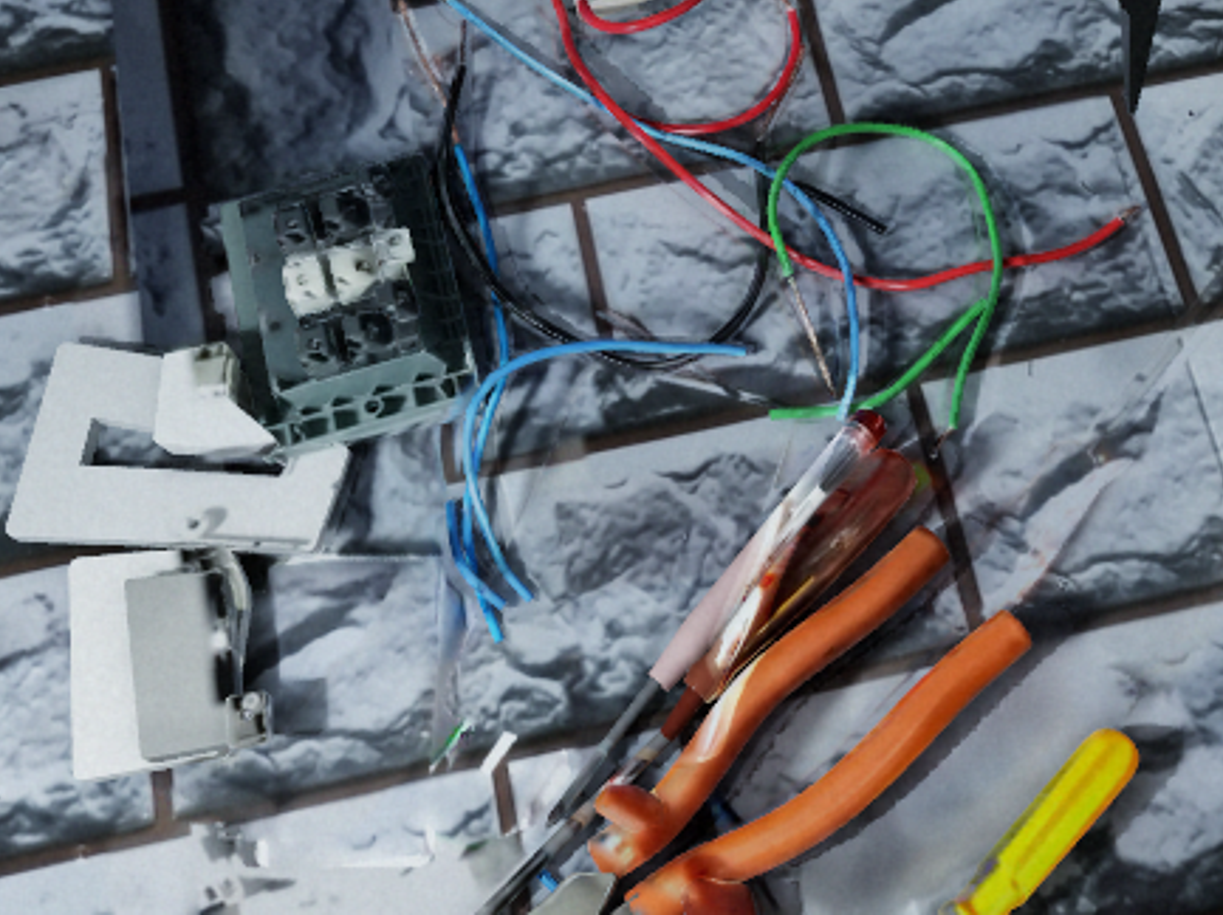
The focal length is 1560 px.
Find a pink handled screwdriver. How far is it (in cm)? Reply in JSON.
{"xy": [699, 636], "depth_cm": 47.5}
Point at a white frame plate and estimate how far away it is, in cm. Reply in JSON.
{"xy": [266, 515], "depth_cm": 49.3}
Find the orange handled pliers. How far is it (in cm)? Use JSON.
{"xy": [755, 693], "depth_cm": 46.4}
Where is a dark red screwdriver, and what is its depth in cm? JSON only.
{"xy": [885, 492], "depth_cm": 48.3}
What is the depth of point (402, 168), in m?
0.54
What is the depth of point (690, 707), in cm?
46.9
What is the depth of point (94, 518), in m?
0.49
